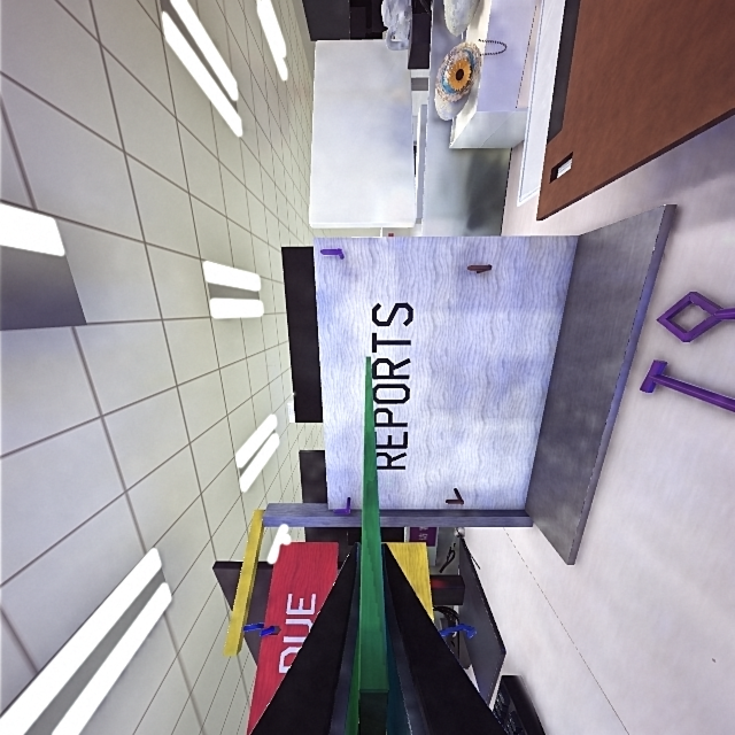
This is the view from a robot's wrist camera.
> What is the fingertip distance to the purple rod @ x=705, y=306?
roughly 30.0 cm
